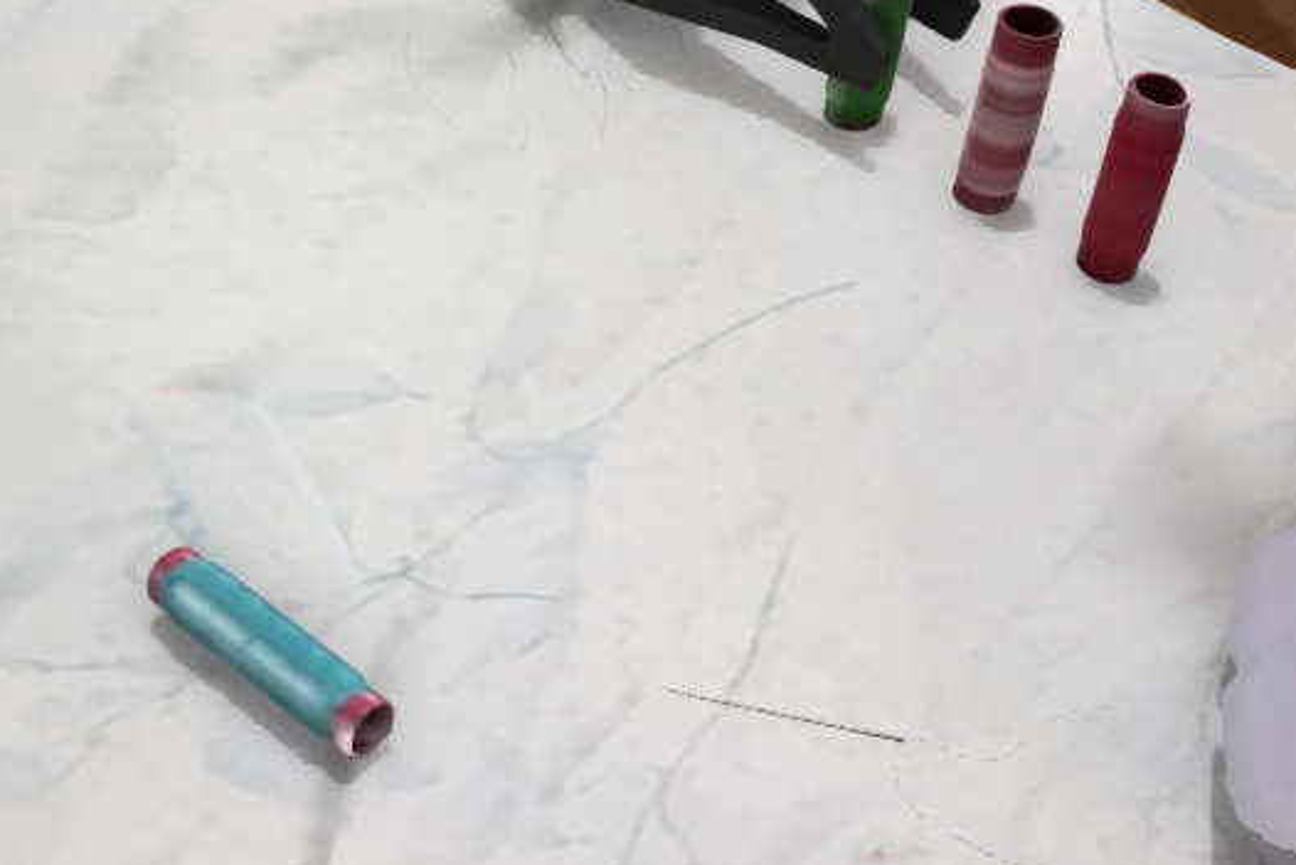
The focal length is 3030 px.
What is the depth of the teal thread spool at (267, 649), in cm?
61.9
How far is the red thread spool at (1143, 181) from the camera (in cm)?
70.3
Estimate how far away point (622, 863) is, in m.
0.601
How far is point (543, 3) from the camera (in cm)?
77.5
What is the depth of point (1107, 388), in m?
0.711
